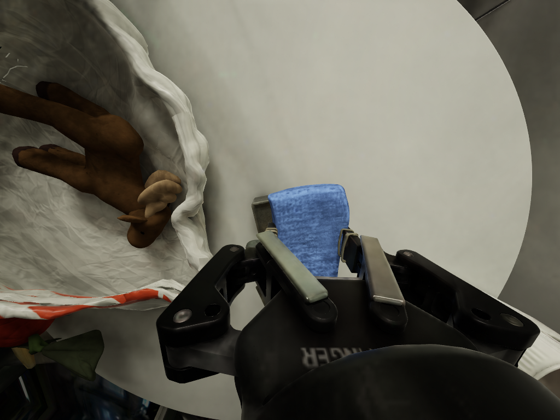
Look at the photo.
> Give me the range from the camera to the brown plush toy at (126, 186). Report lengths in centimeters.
24.6 centimetres
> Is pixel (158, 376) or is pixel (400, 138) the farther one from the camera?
pixel (158, 376)
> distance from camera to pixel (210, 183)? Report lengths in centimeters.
28.7 centimetres
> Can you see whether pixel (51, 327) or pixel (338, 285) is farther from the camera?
pixel (51, 327)
